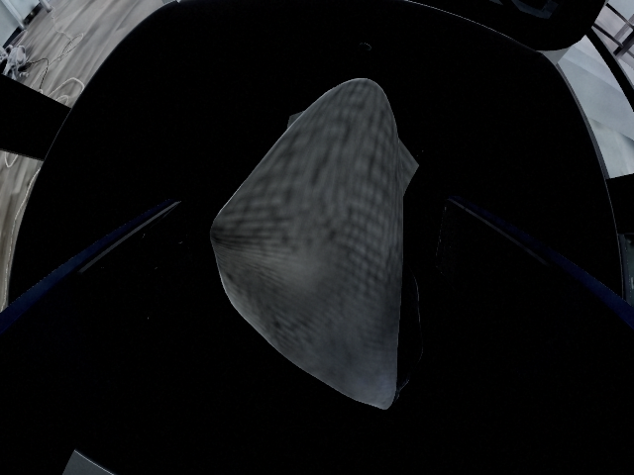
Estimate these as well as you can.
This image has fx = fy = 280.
[request] What distance is the cloth seen at [341, 320] from the camera at? Roughly is fine.
[reply] Approximately 3 in.
[request] Which one is deeper in the image, point [418, 30] or point [128, 92]?
[reply] Point [418, 30] sits farther back.
[request] Give me the depth of point [256, 398]. Roughly is fine.
[reply] Roughly 5 in.
[request] Looking at this photo, what's the depth of point [388, 436]? Roughly is fine.
[reply] It's roughly 5 in from the lens.
[request] Point [510, 398] or point [571, 329], which one's closer?
[reply] Going with point [571, 329].
[request] Please report the distance between the lens and point [612, 223]. Roughly is fine.
[reply] Maybe 5 in.
